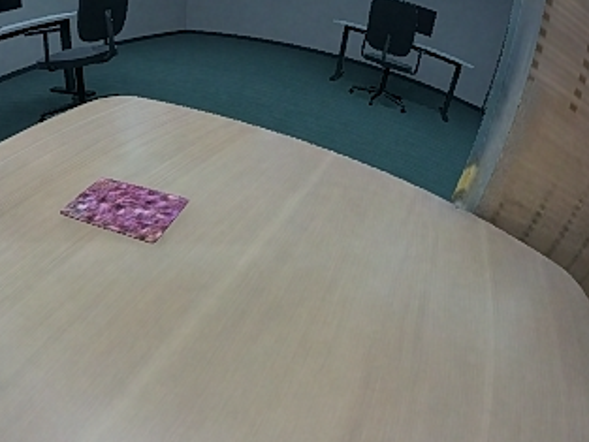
### Depth-wise, the purple patterned card located at (143, 222) or the point at (300, 162): which comes first?
the purple patterned card located at (143, 222)

### how far apart the purple patterned card located at (143, 222) and the point at (177, 307)
approximately 76 millimetres

### Is it the point at (584, 286) or the point at (463, 221) that's closer to the camera?
the point at (463, 221)

### Estimate depth: the point at (177, 307).
approximately 167 millimetres

### Work out which of the point at (164, 281) and the point at (191, 352) is closer to the camera.
the point at (191, 352)

